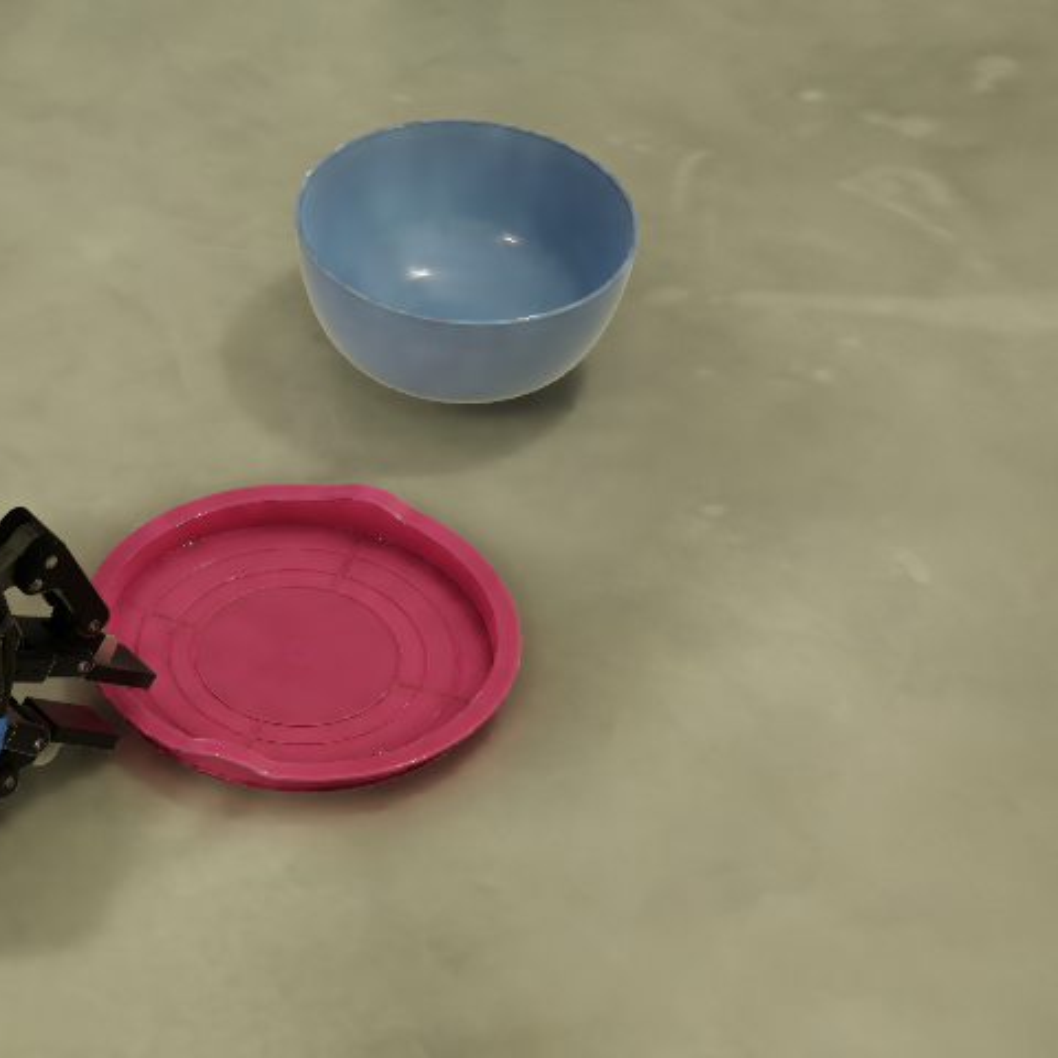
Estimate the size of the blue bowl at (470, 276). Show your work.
True span ≈ 14.2 cm
Opposite edges: (299, 261), (634, 261)
Span in pixels = 634 − 299 = 335 px
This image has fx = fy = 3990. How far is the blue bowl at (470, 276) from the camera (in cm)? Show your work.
Distance from the camera = focal length × true span / span in pixels = 3990 × 14.2 / 335 = 169.1 cm
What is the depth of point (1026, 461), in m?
1.719
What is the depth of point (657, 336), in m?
1.778
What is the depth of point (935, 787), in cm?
156.5
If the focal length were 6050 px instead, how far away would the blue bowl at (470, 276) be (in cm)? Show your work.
Distance from the camera = focal length × true span / span in pixels = 6050 × 14.2 / 335 = 256.4 cm
